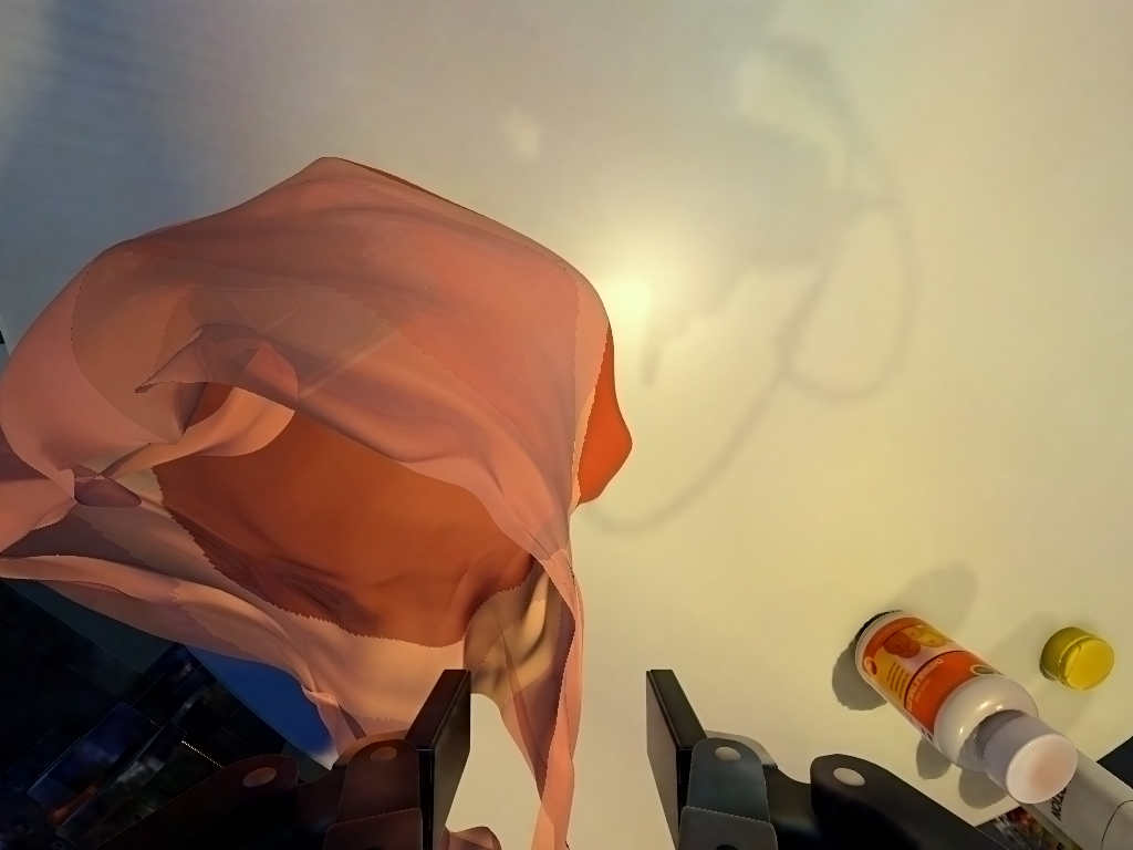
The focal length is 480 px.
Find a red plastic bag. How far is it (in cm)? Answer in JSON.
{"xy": [157, 418], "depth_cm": 11.0}
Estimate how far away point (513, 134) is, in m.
0.241
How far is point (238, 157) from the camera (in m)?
0.228
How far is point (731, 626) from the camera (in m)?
0.310
